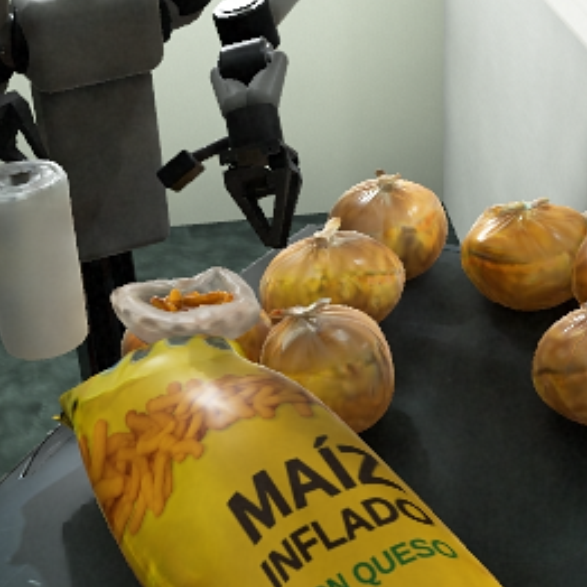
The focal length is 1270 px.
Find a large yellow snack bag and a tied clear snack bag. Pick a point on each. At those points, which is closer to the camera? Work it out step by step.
Large yellow snack bag: at (265, 556), depth: about 102.2 cm
Tied clear snack bag: at (538, 272), depth: about 144.8 cm
Comparison: 102.2 < 144.8
Answer: large yellow snack bag
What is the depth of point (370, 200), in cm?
157.8
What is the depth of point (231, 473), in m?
1.09
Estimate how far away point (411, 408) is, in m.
1.35
